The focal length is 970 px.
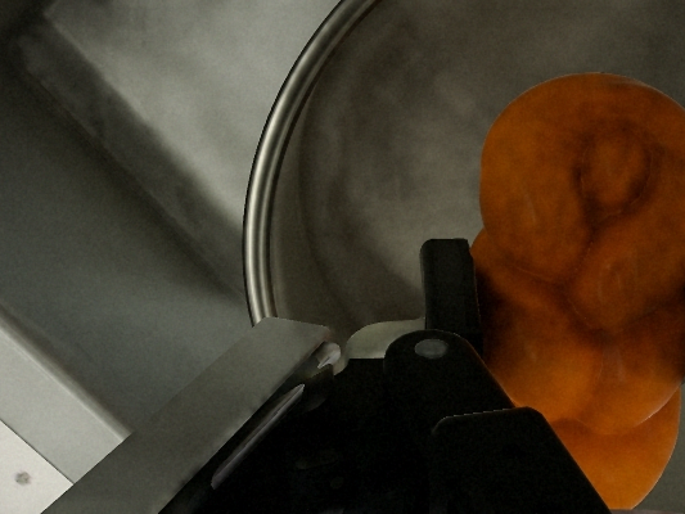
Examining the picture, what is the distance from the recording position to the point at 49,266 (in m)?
0.182

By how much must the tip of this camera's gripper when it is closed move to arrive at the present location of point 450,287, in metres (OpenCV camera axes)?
(-0.024, 0.000, -0.023)

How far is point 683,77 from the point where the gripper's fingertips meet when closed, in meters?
0.076

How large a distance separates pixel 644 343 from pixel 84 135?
0.134m

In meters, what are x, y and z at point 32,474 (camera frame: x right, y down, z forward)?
(-0.056, 0.039, 0.175)

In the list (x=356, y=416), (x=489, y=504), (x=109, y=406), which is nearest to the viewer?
(x=489, y=504)

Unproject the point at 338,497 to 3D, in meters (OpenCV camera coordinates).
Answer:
(0.000, 0.030, 0.120)

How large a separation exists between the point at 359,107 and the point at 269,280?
64mm

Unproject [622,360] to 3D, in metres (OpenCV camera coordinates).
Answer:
(0.044, 0.016, 0.150)

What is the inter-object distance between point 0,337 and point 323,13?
0.322 ft

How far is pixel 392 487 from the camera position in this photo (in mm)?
123

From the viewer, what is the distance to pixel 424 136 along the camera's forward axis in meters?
0.221

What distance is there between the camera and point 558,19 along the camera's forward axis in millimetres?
212

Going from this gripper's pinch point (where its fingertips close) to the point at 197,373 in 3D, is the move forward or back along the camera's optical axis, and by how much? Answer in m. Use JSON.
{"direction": "forward", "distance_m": 0.032}

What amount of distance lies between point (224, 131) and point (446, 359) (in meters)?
0.116

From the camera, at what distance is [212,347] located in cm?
21.1

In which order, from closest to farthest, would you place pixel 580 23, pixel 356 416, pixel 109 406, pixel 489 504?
pixel 489 504, pixel 356 416, pixel 109 406, pixel 580 23

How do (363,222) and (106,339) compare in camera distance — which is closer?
(106,339)

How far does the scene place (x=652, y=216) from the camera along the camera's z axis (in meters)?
0.142

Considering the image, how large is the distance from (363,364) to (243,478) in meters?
0.028

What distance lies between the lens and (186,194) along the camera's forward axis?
0.226 m

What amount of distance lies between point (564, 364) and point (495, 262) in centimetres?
1.9

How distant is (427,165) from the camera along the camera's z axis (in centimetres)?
22.3

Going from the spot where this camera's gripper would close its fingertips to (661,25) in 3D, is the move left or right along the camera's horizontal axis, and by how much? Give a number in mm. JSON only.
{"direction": "right", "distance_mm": 31}

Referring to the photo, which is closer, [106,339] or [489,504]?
[489,504]

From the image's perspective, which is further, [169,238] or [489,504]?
[169,238]

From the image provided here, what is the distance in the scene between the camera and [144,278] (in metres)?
0.206
